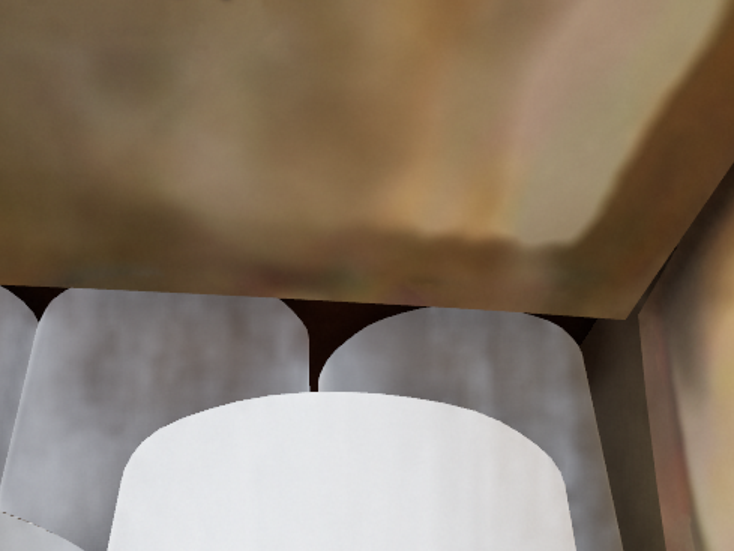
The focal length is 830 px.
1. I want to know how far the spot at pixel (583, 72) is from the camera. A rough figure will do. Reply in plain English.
About 7 centimeters.
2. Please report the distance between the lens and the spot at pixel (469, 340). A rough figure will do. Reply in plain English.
I'd say 11 centimeters.
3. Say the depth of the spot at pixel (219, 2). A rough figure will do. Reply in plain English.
Depth: 6 centimeters.
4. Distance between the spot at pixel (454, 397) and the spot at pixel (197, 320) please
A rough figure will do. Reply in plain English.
Looks like 4 centimeters.
